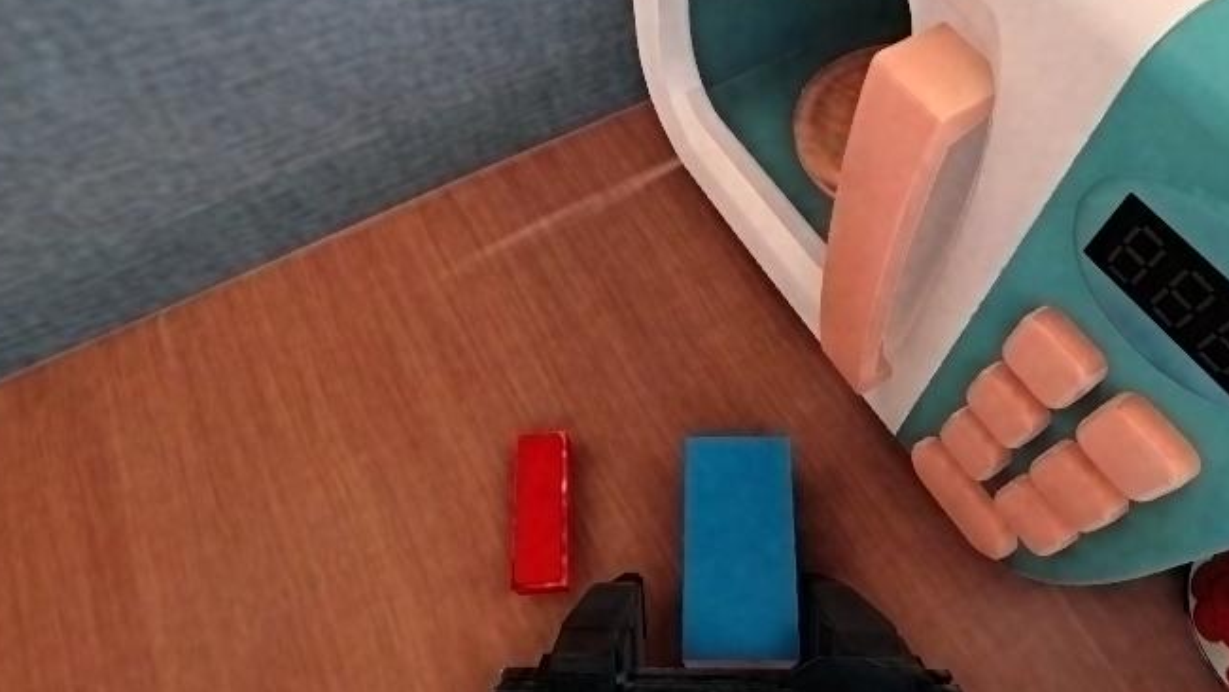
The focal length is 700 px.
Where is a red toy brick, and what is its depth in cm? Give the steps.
Pixel: (543, 519)
Edge pixels: (540, 433), (540, 593)
Size in the image = 593 - 433 = 160 px
Actual size ≈ 4.8 cm
Depth = focal length × actual size / size in the image = 700 × 4.8 / 160 = 21.0 cm
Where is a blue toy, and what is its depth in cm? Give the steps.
Pixel: (730, 473)
Edge pixels: (683, 553), (796, 553)
Size in the image = 796 - 683 = 113 px
Actual size ≈ 2.9 cm
Depth = focal length × actual size / size in the image = 700 × 2.9 / 113 = 18.0 cm
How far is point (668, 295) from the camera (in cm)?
25.2
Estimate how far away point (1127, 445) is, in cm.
12.3
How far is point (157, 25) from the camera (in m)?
0.233
